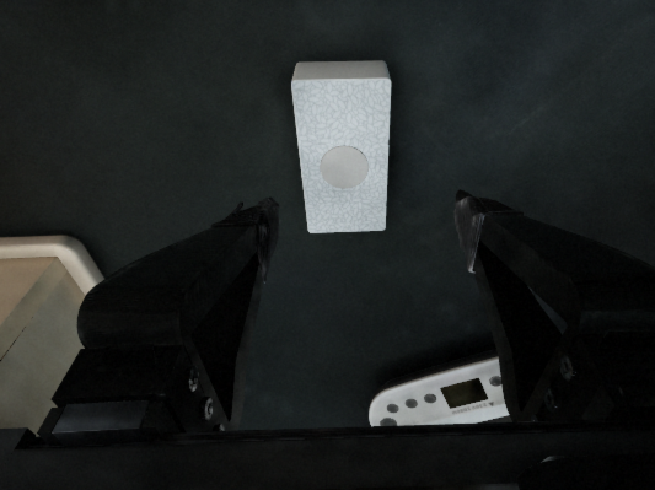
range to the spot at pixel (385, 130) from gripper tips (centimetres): 3.0
